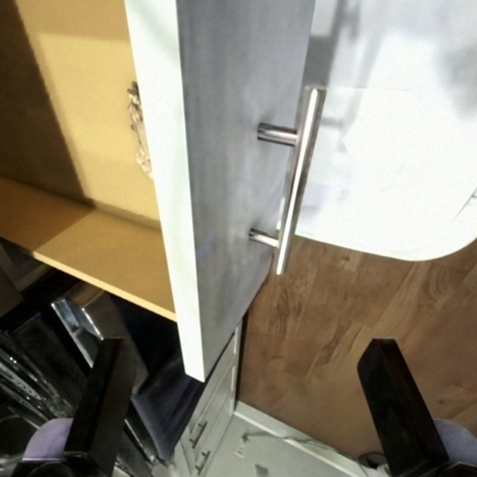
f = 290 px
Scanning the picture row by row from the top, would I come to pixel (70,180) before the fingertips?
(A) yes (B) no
A

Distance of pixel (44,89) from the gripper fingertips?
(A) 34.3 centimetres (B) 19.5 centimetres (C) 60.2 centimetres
A

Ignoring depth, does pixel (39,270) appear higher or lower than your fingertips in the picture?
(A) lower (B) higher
B

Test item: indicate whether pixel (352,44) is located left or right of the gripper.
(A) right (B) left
A

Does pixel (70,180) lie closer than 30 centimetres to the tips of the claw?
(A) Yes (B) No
B

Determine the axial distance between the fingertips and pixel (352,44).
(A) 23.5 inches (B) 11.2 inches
B

